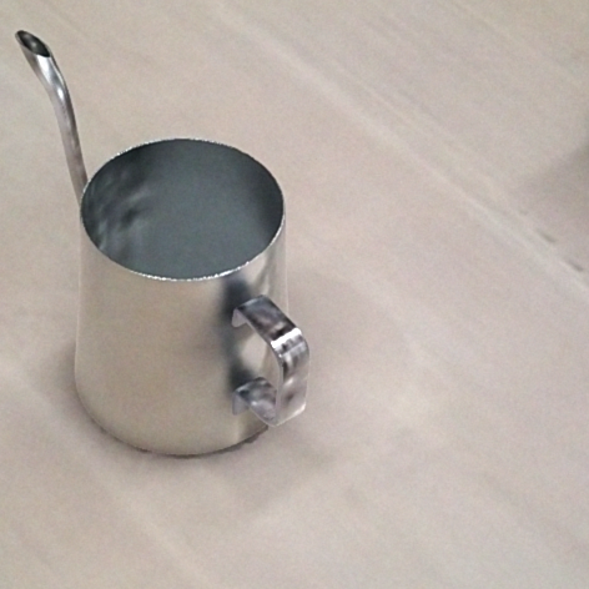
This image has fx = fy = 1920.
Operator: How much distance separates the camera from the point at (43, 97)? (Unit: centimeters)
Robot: 74.6
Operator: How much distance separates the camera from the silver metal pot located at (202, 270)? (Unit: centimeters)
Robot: 66.5
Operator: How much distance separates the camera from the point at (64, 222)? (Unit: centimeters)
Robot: 69.9
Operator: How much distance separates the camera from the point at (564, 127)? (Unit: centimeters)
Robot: 74.5
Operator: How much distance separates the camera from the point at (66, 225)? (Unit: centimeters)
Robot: 69.8
